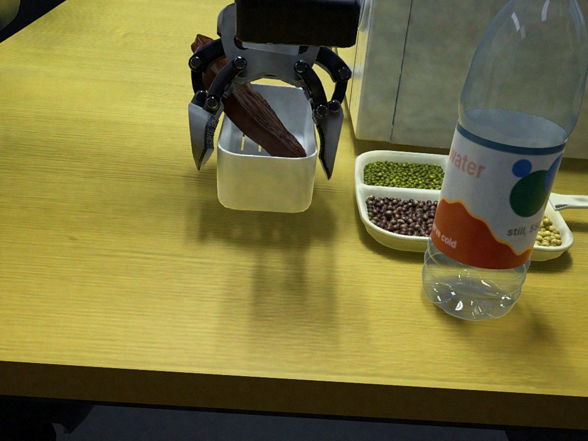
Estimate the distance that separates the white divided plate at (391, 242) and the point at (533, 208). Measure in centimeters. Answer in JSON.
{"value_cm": 12.3}
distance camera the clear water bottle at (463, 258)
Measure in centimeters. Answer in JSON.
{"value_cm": 40.0}
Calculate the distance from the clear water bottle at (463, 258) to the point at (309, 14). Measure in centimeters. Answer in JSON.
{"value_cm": 16.9}
